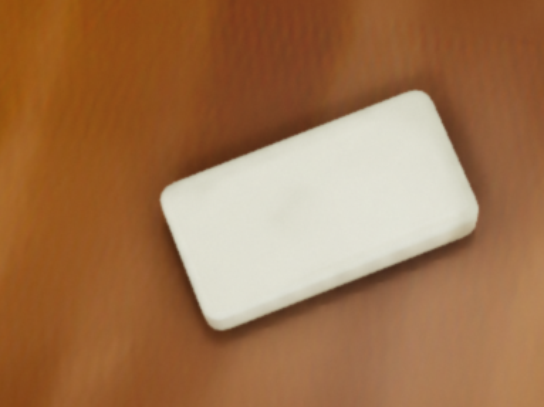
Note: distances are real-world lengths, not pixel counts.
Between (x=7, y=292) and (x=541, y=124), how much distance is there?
0.097 m

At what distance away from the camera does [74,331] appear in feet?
1.004

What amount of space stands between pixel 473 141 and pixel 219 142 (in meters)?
0.044

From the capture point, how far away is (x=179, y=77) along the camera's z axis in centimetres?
31.7

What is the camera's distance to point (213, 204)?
299 mm

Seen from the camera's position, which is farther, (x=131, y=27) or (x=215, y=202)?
(x=131, y=27)

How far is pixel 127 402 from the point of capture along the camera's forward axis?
302 millimetres

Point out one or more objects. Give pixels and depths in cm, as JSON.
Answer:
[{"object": "white rectangular block", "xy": [325, 206], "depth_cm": 29.8}]

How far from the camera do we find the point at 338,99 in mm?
315

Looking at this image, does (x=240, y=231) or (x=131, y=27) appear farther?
(x=131, y=27)

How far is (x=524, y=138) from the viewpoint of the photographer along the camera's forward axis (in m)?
0.311

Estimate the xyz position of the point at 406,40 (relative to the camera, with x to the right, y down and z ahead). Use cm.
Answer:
(2.4, -2.9, 31.7)

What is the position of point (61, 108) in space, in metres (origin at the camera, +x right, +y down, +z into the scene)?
(-0.037, -0.017, 0.317)

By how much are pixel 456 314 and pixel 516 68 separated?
0.045 metres

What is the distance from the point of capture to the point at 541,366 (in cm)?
30.0

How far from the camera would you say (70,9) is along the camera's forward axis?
0.322 metres

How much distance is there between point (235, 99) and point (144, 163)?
2.0 centimetres
